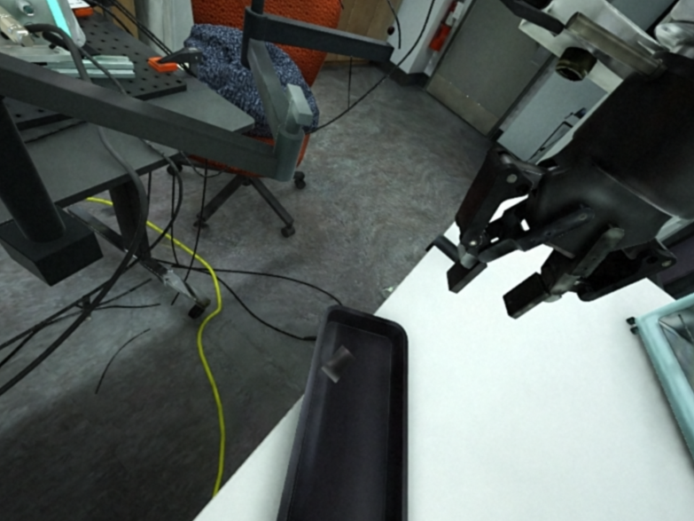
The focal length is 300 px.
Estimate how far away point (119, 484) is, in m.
0.755
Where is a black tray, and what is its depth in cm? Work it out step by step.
Pixel: (346, 447)
Edge pixels: (293, 442), (408, 443)
Size in the image = sqrt((408 - 293)^2 + (443 - 442)^2) = 115 px
Physical size: about 12.1 cm
Distance from the camera = focal length * physical size / size in the image = 300 * 12.1 / 115 = 31.6 cm
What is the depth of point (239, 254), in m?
1.284
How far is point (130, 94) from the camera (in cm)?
51.7
